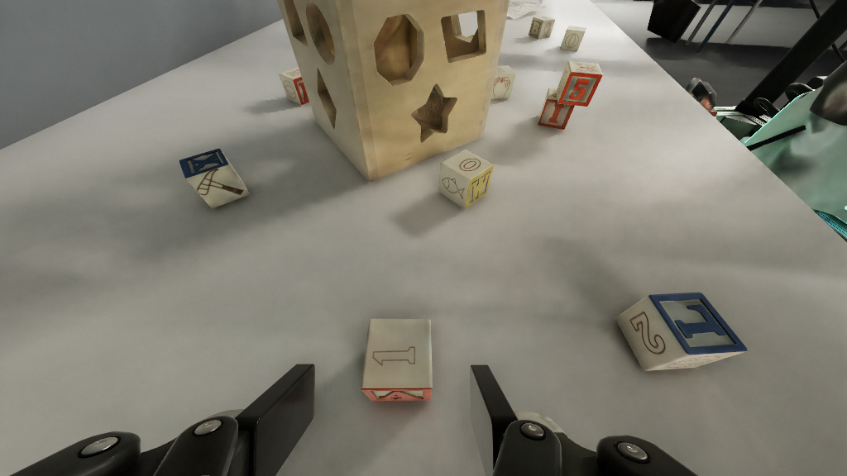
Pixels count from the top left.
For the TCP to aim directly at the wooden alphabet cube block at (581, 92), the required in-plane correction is 17.0 centimetres right and 21.4 centimetres up.
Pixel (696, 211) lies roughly 27.4 centimetres from the fingertips.
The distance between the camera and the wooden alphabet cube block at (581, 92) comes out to 26.1 centimetres.
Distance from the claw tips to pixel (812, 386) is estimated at 21.7 centimetres.
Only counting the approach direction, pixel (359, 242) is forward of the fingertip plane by 8.1 centimetres.
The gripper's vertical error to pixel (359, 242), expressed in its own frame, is 6.2 centimetres up.
